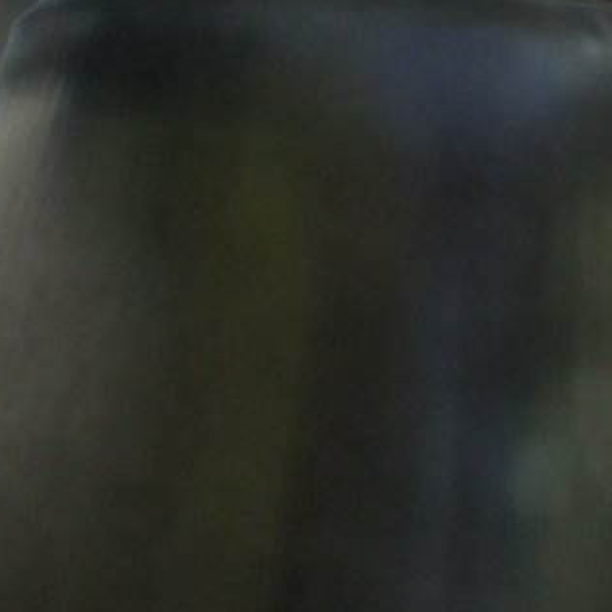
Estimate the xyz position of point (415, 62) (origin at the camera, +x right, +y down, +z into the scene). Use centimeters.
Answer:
(0.5, -1.1, 6.0)

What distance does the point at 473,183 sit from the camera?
2.32 inches

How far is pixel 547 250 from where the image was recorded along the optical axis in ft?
0.193

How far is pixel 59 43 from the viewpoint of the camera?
0.069m

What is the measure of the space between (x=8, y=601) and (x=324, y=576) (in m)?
0.016

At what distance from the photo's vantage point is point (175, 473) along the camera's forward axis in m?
0.060

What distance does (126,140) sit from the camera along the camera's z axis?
6.4cm

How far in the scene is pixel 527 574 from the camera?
57mm

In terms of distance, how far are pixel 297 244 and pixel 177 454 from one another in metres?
0.010

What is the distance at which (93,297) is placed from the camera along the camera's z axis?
6.3 centimetres

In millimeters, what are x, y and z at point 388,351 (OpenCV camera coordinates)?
(4, 2, 58)

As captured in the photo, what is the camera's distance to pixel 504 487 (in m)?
0.058

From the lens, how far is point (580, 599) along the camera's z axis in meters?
0.058

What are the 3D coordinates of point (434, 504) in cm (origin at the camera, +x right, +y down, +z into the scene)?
(0.5, 0.8, 5.7)
